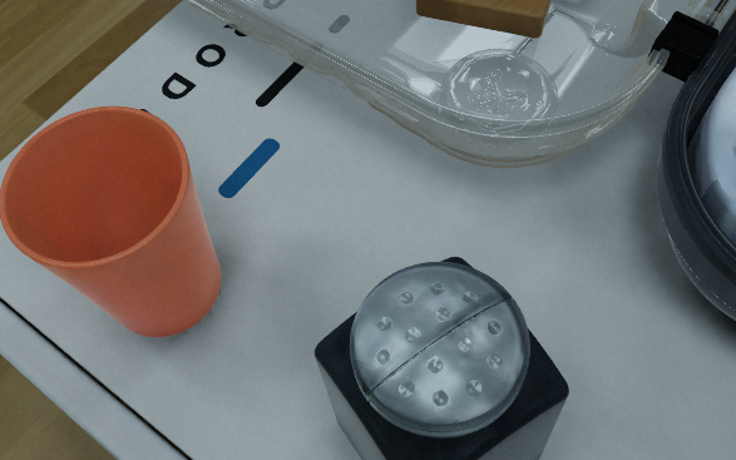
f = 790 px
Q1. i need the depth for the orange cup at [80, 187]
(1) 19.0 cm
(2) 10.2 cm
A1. 1

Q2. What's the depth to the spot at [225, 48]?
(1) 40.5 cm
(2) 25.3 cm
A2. 2

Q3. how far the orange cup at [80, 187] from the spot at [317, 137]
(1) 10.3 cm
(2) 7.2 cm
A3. 2

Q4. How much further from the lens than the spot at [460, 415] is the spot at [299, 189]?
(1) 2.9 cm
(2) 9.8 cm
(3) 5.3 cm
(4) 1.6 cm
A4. 2

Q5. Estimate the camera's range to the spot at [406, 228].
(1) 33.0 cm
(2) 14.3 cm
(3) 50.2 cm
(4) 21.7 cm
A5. 4

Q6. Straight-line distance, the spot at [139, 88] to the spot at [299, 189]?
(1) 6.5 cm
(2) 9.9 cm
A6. 1

